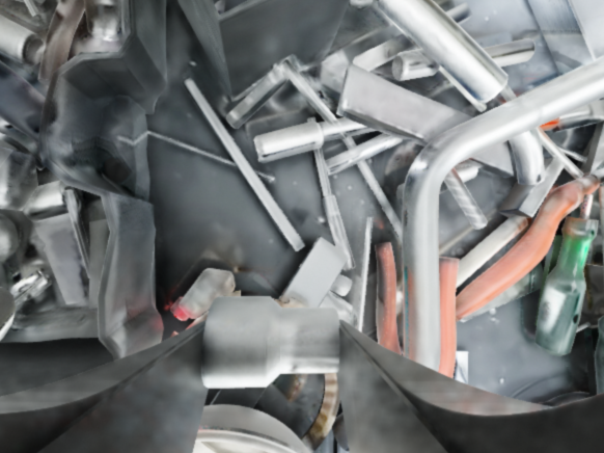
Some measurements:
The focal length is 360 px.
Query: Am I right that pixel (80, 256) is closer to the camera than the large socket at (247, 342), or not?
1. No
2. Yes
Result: 1
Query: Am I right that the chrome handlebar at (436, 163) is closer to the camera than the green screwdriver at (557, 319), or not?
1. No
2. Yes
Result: 2
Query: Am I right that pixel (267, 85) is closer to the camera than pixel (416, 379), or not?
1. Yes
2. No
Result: 2
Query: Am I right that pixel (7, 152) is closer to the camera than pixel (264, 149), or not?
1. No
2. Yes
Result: 2
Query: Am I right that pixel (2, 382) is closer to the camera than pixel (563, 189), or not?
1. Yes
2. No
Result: 1
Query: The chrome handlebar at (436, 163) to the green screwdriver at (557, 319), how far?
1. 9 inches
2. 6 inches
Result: 2
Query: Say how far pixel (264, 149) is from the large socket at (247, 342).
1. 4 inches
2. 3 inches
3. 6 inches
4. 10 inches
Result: 3
